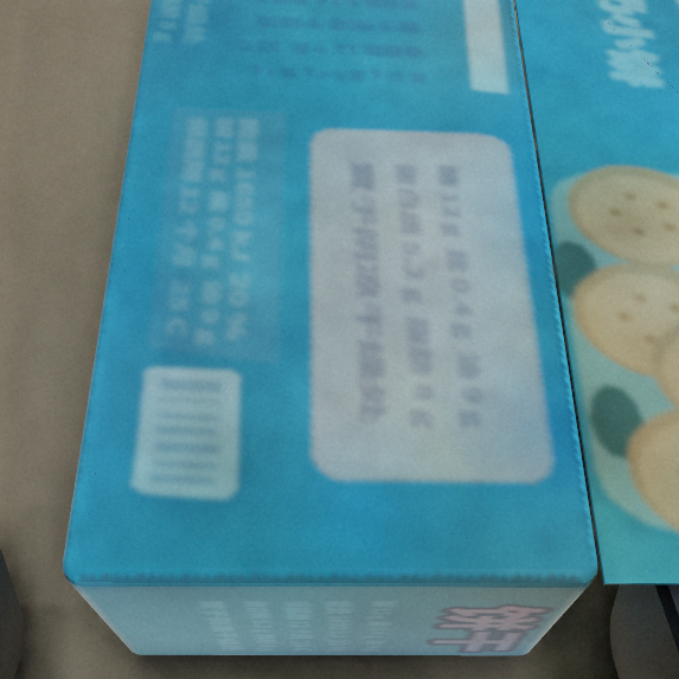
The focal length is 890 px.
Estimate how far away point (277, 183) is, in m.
0.12
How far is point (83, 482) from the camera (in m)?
0.10
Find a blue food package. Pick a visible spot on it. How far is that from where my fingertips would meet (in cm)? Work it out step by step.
Where the fingertips would meet: at (317, 553), depth ≈ 13.0 cm
Blue food package: at (316, 151), depth ≈ 12.8 cm
Ahead = object depth − fingertip depth = 12.8 − 13.0 = -0.2 cm
Right of the fingertips ≈ 0.0 cm
Down from the fingertips ≈ -5.8 cm
Total distance = √(ahead² + right² + down²) = √((-0.2)² + 0.0² + (-5.8)²) = 5.8 cm
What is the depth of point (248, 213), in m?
0.12
